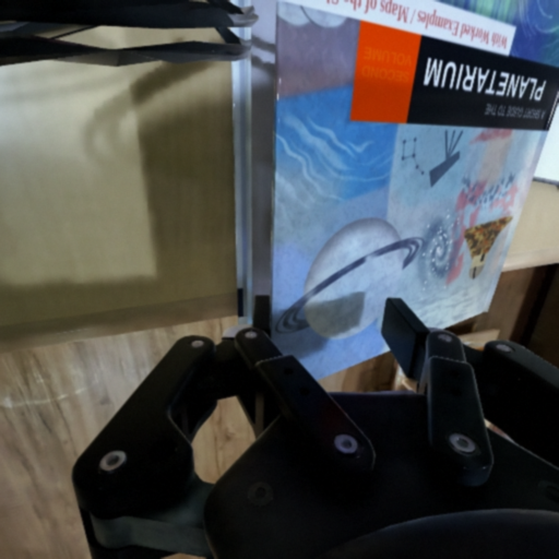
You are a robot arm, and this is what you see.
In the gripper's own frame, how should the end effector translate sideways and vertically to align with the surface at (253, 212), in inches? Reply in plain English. Move the gripper 1.4 in left and 1.9 in up.
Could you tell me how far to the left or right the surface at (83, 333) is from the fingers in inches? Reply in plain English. Looks like 5.4 in left.
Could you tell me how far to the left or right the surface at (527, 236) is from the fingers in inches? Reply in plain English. Looks like 7.6 in right.
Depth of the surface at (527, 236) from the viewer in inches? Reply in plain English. That's 11.2 in.
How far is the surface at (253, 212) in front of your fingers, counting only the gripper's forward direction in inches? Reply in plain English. Roughly 0.7 in ahead of the tips.
